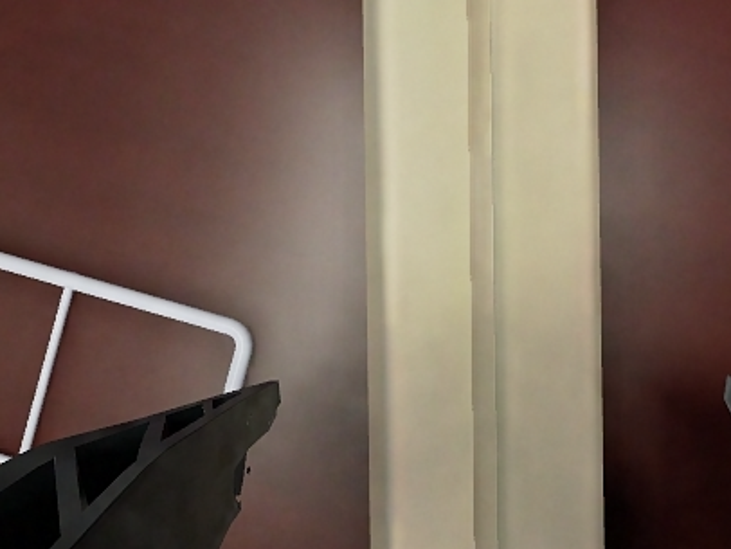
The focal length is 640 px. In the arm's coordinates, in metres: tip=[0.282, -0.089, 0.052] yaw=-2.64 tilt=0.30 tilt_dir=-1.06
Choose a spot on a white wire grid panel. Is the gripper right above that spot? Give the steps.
White wire grid panel: at (242, 362)
Spot straight below the gripper: (493, 364)
Error right in the image ~ -0.063 m
Error up in the image ~ -0.001 m
Image right, in the arm's axes = (cos(yaw), sin(yaw)) = (cos(-2.64), sin(-2.64)) = (-0.877, -0.481)
Image up, in the arm's axes = (-sin(yaw), cos(yaw)) = (0.481, -0.877)
Move = error right * image right + error up * image up = -0.063 * (-0.877, -0.481) + (-0.001) * (0.481, -0.877) = (0.055, 0.031) m
Target = tip + move = (0.282, -0.089) + (0.055, 0.031) = (0.337, -0.058) m
Length of the move = sqrt(0.055**2 + 0.031**2) = 0.063 m
Lined up (within 0.02 m)? 0.063 >= 0.02, so no
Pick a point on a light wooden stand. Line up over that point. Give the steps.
Light wooden stand: at (490, 18)
Spot straight below the gripper: (493, 364)
Error right in the image ~ 0.001 m
Error up in the image ~ 0.077 m
Image right, in the arm's axes = (cos(yaw), sin(yaw)) = (cos(-2.64), sin(-2.64)) = (-0.877, -0.481)
Image up, in the arm's axes = (-sin(yaw), cos(yaw)) = (0.481, -0.877)
Move = error right * image right + error up * image up = 0.001 * (-0.877, -0.481) + 0.077 * (0.481, -0.877) = (0.036, -0.068) m
Target = tip + move = (0.282, -0.089) + (0.036, -0.068) = (0.318, -0.157) m
Length of the move = sqrt(0.036**2 + (-0.068)**2) = 0.077 m
Lined up before moving (within 0.02 m)? 0.077 >= 0.02, so no
